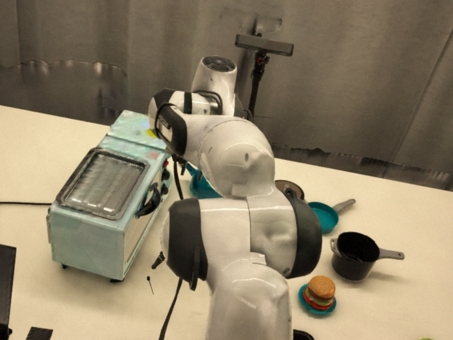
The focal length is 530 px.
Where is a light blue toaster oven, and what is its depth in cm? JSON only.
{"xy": [118, 250], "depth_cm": 123.3}
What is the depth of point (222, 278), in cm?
63.5
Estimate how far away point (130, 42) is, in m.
1.834
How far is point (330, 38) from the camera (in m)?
1.726
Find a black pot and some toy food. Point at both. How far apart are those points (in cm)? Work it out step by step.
Black pot: at (361, 257), depth ≈ 149.9 cm
Toy food: at (318, 283), depth ≈ 132.2 cm
Difference across the image ≈ 15.4 cm
Depth difference = 149.9 − 132.2 = 17.7 cm
Distance = √(difference across the image² + depth difference²) = √(15.4² + 17.7²) = 23.5 cm
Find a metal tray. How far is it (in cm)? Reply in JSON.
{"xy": [110, 180], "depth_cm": 131.7}
